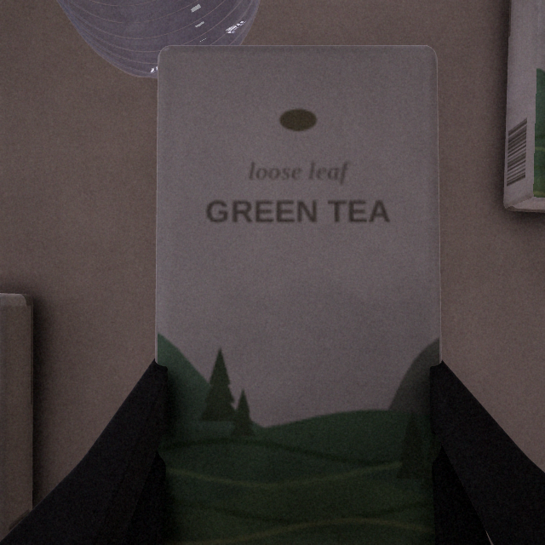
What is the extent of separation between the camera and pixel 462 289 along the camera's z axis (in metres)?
0.20

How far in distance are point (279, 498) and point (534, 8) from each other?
0.17 meters

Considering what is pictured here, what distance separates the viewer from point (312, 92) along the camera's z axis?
0.11m

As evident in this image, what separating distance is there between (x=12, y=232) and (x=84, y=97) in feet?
0.18

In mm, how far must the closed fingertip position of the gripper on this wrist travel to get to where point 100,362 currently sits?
104

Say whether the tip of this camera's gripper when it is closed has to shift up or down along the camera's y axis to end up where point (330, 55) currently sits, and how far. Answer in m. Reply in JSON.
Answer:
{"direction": "up", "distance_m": 0.064}

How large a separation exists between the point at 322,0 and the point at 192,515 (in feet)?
0.58

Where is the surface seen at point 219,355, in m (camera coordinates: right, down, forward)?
(-0.010, 0.016, 0.112)

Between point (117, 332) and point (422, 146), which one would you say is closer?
point (422, 146)

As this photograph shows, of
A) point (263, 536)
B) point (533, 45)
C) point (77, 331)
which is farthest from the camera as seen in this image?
point (77, 331)

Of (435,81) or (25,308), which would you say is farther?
(25,308)

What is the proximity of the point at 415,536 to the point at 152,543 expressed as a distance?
0.05m

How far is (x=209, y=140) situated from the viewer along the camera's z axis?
0.11 metres

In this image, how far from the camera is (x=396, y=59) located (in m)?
0.11

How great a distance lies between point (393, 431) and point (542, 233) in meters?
0.12

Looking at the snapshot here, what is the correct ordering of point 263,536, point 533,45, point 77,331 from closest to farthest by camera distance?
1. point 263,536
2. point 533,45
3. point 77,331

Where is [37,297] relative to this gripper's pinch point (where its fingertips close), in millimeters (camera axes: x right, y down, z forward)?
(-88, -12, 82)

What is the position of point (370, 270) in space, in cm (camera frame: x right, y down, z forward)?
(1.9, 0.0, 11.2)

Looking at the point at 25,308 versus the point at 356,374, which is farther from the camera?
the point at 25,308

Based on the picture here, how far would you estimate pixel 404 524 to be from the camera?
4.34 inches

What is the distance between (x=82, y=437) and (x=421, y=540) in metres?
0.13

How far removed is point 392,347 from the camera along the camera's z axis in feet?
0.37

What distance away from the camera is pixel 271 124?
0.373ft

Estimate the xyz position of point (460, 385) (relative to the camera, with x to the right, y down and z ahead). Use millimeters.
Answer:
(34, 21, 105)

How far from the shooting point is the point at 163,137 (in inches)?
4.48

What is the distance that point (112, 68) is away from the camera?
208 millimetres

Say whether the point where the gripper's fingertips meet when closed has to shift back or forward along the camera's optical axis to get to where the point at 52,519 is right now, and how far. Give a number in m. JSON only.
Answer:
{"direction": "back", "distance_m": 0.047}
